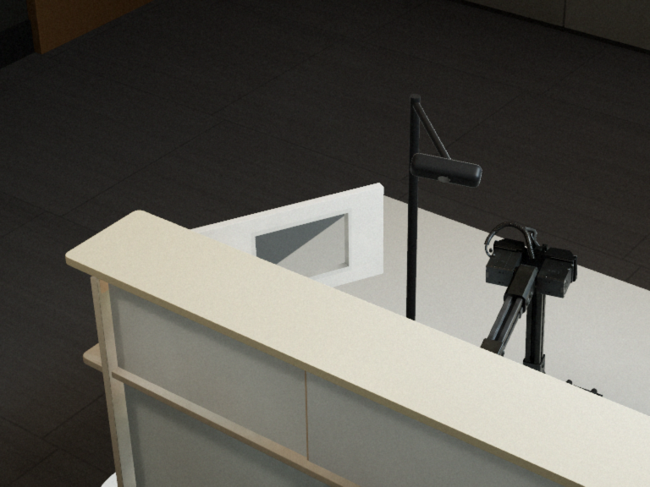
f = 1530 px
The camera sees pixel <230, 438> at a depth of 5.5 feet.
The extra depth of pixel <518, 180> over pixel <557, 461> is 7.6 feet.
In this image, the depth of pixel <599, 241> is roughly 11.4 feet.
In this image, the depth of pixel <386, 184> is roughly 12.1 feet.
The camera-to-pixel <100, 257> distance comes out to 5.5 feet.
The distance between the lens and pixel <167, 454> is 5.8 feet.
